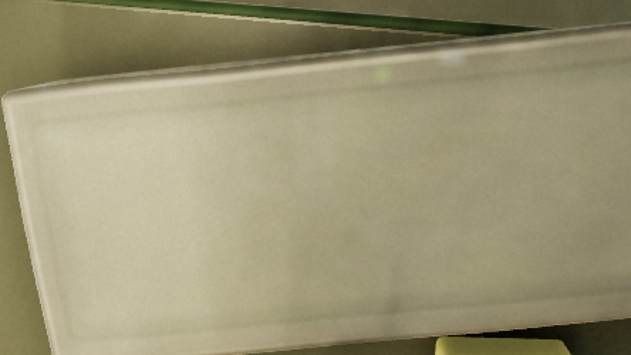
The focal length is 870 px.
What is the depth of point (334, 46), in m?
0.172
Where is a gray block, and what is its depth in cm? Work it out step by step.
Location: (554, 171)
Edge pixels: (377, 47), (406, 337)
Size in pixels = sqrt((406 - 377)^2 + (337 - 47)^2) = 291 px
Real size ≈ 5.1 cm
Distance from the camera = focal length * real size / size in pixels = 870 * 5.1 / 291 = 15.2 cm
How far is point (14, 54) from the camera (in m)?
0.172
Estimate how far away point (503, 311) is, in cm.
15.4
